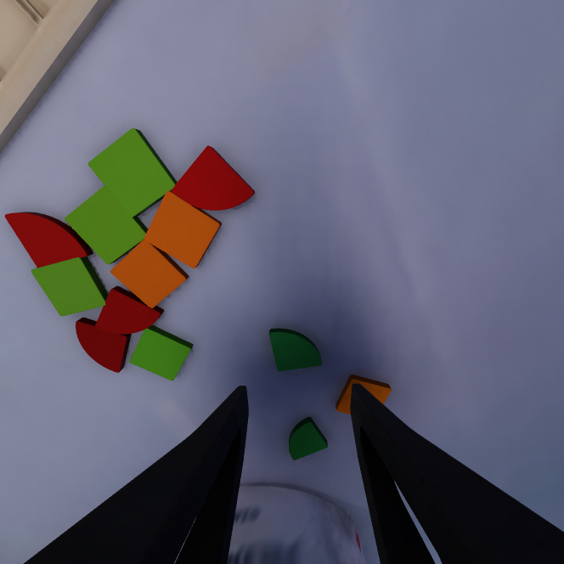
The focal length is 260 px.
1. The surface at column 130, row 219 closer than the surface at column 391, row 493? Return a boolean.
false
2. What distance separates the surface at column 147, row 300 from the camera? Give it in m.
0.135 metres
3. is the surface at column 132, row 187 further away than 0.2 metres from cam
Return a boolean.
false
